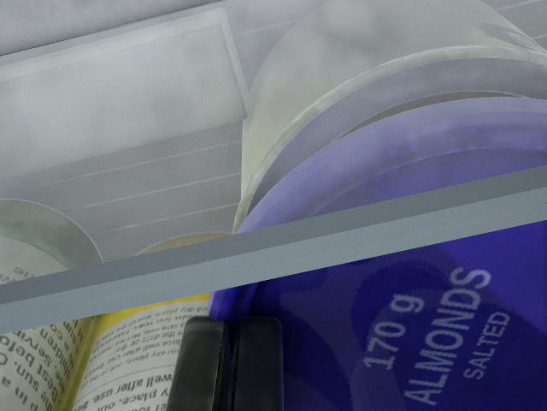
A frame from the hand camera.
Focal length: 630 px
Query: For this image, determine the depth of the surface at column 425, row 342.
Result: Around 10.7 cm
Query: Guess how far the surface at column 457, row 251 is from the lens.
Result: Around 9.8 cm
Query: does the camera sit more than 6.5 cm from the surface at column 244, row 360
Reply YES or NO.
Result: YES
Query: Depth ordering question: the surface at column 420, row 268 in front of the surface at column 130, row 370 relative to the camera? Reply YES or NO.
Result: YES
